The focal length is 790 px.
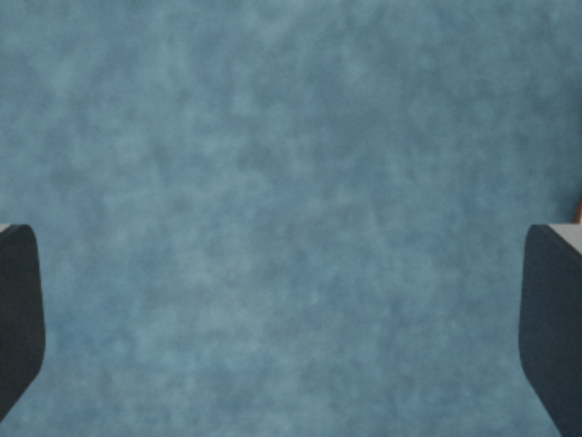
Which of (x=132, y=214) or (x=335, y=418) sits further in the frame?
(x=335, y=418)

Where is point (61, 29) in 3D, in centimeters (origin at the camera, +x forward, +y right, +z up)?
(33.4, -9.6, 7.9)

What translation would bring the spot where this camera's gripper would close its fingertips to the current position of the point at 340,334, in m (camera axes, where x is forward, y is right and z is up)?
(0.257, 0.024, -0.044)

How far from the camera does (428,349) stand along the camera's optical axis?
37.6 centimetres

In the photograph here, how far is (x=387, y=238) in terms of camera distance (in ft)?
1.20

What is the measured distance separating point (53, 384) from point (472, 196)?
0.687 feet

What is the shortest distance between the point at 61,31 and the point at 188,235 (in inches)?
4.02

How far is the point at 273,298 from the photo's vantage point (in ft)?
1.20

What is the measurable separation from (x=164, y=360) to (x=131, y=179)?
8.4 cm

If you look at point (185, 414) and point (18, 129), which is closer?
point (18, 129)

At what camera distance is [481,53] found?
0.35 metres

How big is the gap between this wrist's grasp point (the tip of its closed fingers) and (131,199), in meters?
0.25

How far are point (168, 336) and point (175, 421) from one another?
0.136ft

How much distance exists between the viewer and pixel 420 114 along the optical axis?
13.97 inches

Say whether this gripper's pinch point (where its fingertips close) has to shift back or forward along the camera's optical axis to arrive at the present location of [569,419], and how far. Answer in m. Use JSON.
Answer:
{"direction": "back", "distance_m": 0.021}

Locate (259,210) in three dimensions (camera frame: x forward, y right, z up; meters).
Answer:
(0.356, -0.014, 0.004)

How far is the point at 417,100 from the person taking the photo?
35.4 centimetres

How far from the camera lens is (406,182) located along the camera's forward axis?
360 mm

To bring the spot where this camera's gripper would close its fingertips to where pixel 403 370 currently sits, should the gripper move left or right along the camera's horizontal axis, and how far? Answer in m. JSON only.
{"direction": "right", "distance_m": 0.055}

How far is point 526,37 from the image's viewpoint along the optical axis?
1.157 ft

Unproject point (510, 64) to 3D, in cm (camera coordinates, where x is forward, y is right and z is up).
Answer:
(35.4, 9.9, 6.9)

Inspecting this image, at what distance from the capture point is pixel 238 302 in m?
0.36

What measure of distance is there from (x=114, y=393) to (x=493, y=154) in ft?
0.68

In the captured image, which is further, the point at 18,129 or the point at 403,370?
the point at 403,370

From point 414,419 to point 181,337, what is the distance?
0.12 m
